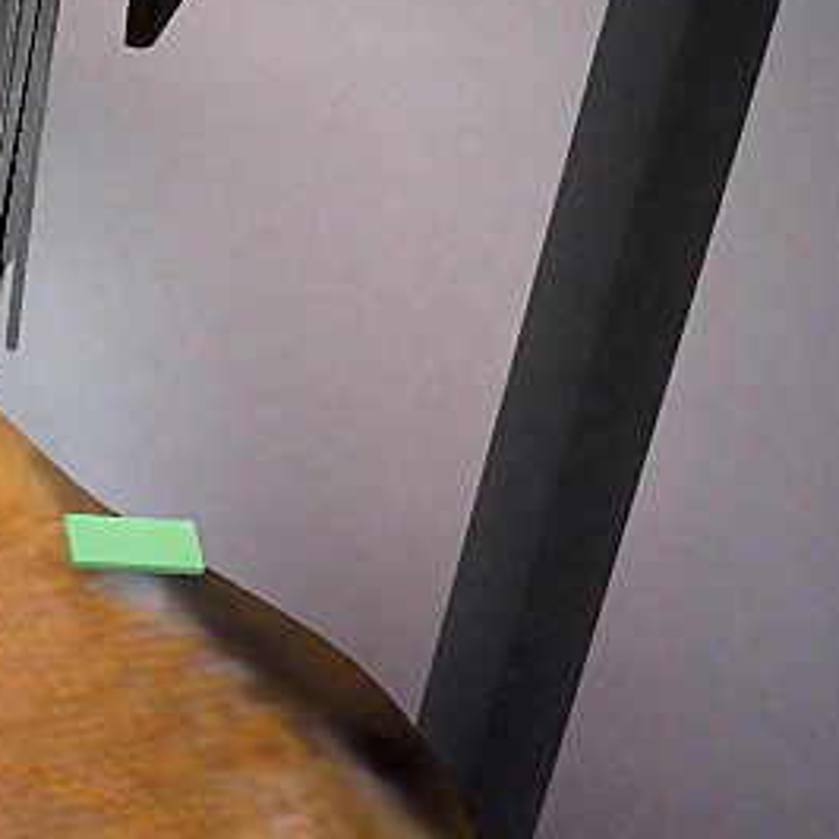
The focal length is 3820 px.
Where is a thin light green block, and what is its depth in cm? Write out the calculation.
Location: (124, 553)
Opposite edges: (66, 540), (198, 547)
Apparent span = √((198 - 66)² + (547 - 540)²) = 132 px
Real span ≈ 1.7 cm
Depth = focal length · real span / apparent span = 3820 · 1.7 / 132 = 49.2 cm
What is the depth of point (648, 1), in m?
1.28
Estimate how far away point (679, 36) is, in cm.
127.5
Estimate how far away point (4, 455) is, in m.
0.50
